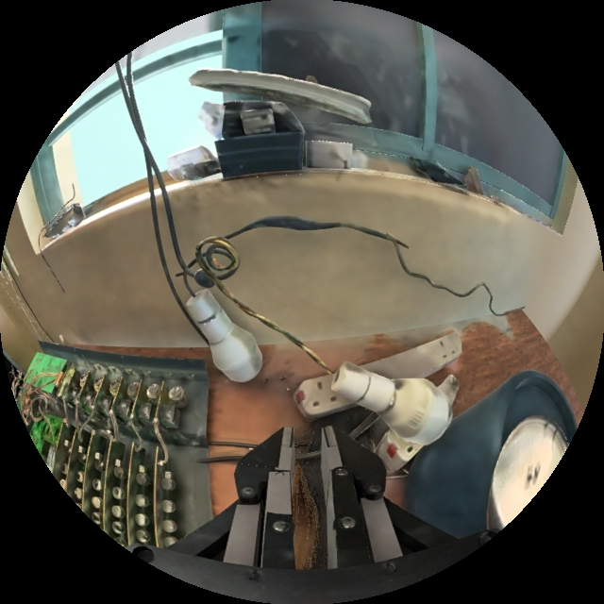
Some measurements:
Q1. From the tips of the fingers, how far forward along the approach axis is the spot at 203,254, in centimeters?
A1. 5.8 cm.

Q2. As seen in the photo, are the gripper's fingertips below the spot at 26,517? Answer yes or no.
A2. No.

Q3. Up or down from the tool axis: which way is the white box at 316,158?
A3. Up.

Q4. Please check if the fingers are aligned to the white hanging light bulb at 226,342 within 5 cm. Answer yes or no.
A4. No.

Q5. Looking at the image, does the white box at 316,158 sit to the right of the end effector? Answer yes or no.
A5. Yes.

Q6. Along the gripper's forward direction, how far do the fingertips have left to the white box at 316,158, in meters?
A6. 0.056 m.

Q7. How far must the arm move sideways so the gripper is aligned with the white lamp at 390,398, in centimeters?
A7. Right by 8.0 cm.

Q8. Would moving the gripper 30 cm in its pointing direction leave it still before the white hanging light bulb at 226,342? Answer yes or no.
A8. No.

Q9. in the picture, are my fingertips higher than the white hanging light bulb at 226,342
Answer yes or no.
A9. No.

